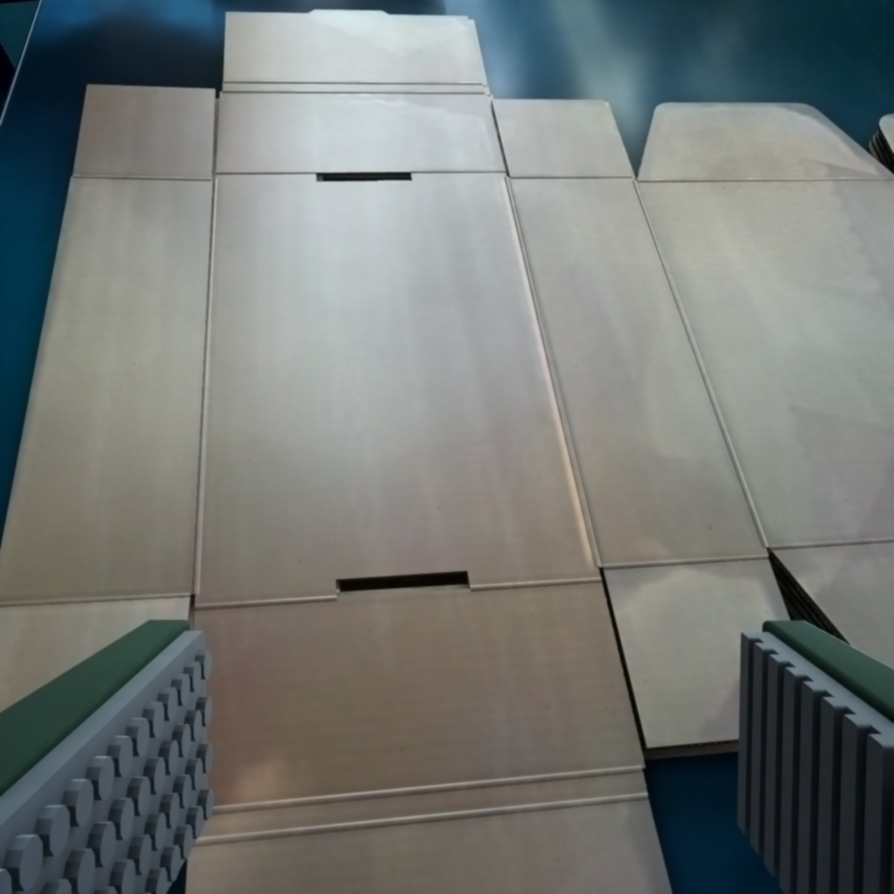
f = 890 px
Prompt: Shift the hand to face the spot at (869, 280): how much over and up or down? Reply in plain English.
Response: For a straight-on approach to the spot at (869, 280), shift the end effector 6.1 inches right and 3.1 inches up.

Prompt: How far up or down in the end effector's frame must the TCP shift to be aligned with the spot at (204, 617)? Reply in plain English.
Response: In the gripper's frame, the vertical correction needed to align with the spot at (204, 617) is 0.8 inches down.

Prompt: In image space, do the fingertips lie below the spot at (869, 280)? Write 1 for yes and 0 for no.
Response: 1.

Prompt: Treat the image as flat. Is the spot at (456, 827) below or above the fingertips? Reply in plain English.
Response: In the image, the spot at (456, 827) is below the fingertips.

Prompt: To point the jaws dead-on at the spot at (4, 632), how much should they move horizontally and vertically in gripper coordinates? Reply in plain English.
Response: The sideways and vertical offset from the gripper's axis to the spot at (4, 632) is 4.5 inches left and 0.9 inches down.

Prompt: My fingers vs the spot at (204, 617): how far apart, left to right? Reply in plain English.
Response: The left/right gap between the gripper fingers and the spot at (204, 617) measures 2.6 inches left.

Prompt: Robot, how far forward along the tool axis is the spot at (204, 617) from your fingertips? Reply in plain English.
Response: For the fingertips to be even with the spot at (204, 617), the arm must advance 5.2 inches.

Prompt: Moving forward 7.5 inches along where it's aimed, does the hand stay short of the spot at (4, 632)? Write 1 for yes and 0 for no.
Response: 0

